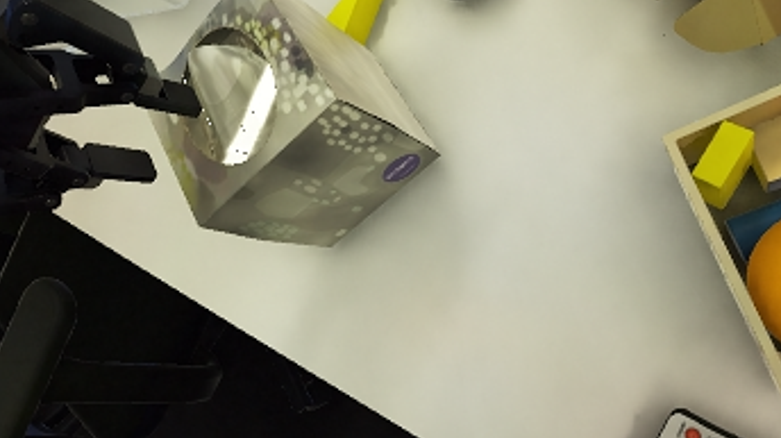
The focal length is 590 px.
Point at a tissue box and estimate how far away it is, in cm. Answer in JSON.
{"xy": [273, 123], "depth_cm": 31.9}
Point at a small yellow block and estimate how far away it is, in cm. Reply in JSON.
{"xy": [716, 189], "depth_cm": 28.2}
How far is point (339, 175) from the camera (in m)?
0.368
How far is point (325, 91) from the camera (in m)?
0.307
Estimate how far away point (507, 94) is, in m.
0.403
